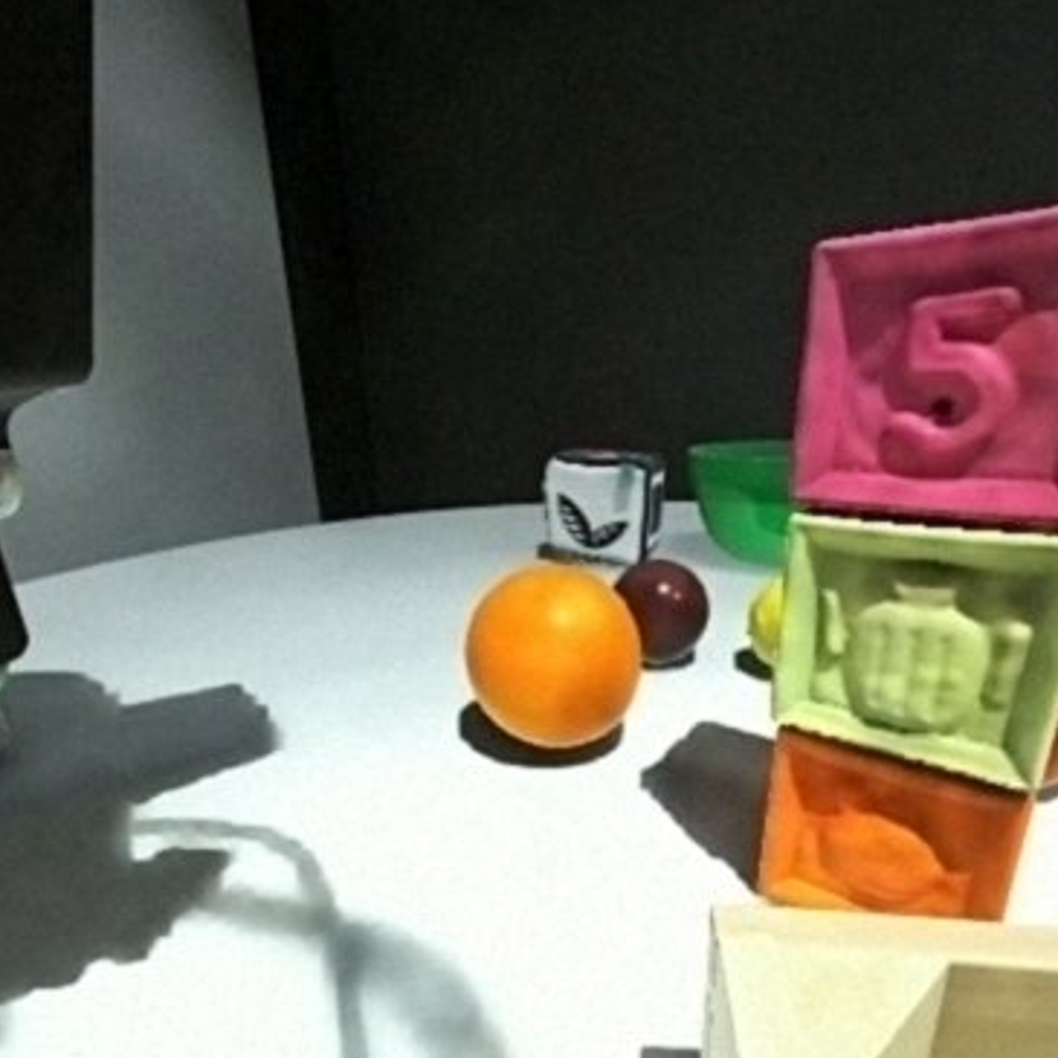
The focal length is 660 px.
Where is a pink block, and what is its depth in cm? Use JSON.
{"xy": [966, 366], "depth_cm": 12.0}
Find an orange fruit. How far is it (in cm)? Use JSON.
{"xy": [526, 665], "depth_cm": 22.2}
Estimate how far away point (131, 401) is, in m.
0.72
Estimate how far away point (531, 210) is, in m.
0.90
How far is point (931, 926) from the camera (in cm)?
10.3
